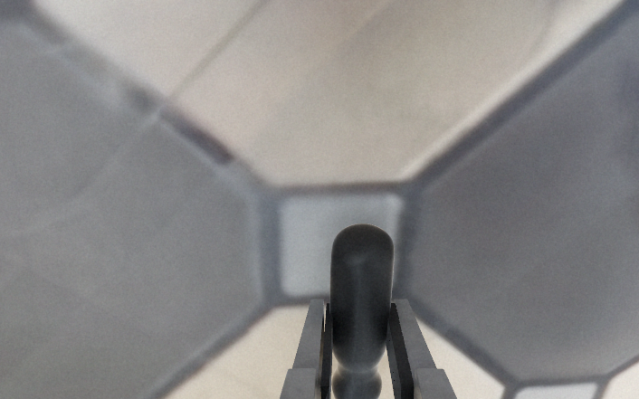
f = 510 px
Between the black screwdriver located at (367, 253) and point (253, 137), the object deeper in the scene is point (253, 137).
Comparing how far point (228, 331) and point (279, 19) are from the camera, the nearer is point (279, 19).
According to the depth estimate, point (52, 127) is 150 millimeters from the camera.
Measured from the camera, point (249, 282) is 185 millimeters away.
